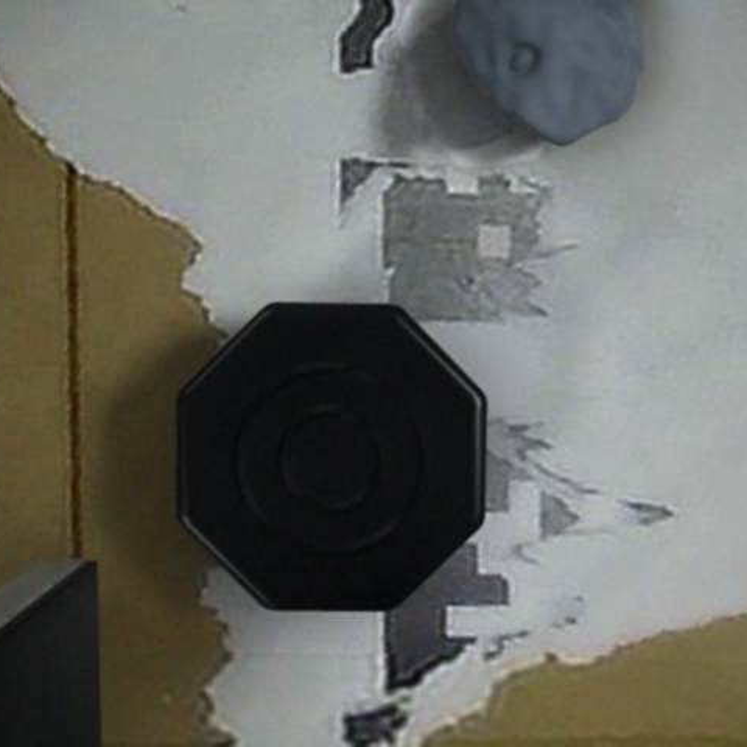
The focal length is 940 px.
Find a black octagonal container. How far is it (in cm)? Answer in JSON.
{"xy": [291, 438], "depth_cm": 15.1}
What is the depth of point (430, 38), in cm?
17.5
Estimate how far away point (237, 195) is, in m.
0.176
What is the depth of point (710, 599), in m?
0.182
